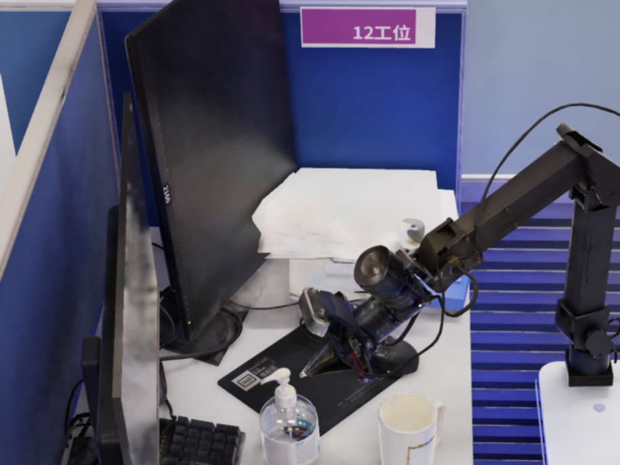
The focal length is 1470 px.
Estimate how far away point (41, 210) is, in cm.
201.9
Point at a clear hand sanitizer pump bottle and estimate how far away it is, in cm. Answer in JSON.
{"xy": [299, 445], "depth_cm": 210.9}
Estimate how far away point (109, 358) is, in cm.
181.1
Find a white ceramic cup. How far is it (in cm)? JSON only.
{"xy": [423, 424], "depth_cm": 211.8}
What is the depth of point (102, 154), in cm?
242.4
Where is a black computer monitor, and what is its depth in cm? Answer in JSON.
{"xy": [120, 434], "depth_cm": 159.7}
